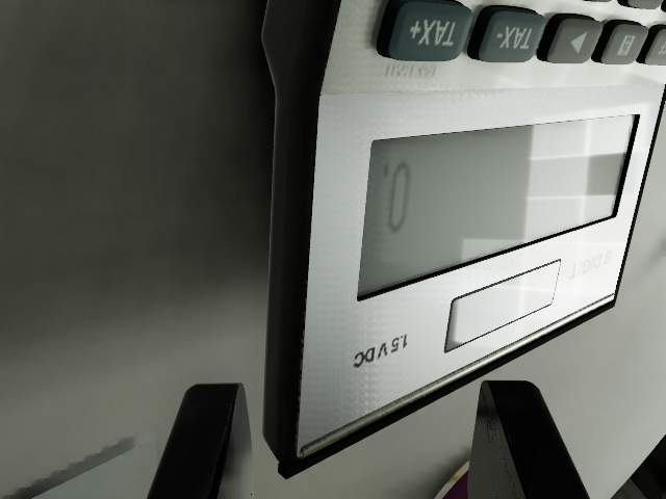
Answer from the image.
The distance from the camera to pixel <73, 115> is three inches.
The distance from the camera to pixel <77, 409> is four inches.
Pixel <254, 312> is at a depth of five inches.
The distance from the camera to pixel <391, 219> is four inches.
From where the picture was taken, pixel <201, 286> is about four inches away.
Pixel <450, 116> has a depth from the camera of four inches.
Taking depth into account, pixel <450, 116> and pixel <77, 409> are three inches apart.
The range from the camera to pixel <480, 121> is four inches.
